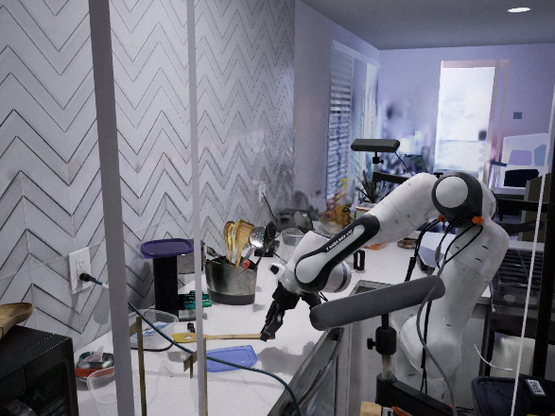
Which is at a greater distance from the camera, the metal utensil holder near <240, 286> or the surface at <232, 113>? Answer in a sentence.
Of the metal utensil holder near <240, 286> and the surface at <232, 113>, the camera is farther from the surface at <232, 113>.

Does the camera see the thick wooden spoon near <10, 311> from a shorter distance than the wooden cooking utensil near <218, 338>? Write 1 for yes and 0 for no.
1

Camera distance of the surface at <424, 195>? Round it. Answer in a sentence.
From the lens, the surface at <424, 195> is about 1.1 m away.

